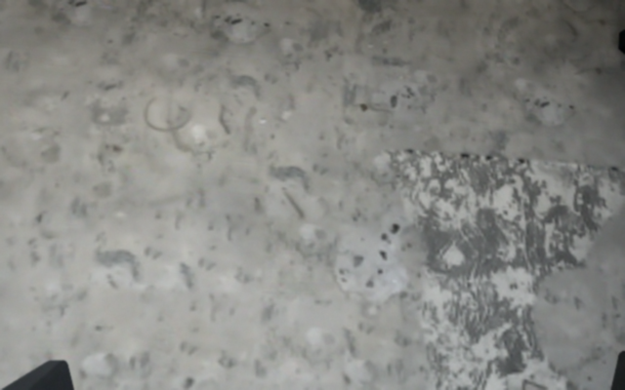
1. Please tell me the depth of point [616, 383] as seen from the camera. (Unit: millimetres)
110 millimetres
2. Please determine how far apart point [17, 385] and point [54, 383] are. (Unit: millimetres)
7 millimetres
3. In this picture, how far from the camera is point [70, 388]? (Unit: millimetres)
112 millimetres
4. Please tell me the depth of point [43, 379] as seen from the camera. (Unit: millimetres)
101 millimetres
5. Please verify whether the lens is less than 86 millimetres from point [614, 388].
Nope
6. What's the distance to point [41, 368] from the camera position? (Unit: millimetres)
105 millimetres
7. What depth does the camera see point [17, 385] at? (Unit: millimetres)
98 millimetres
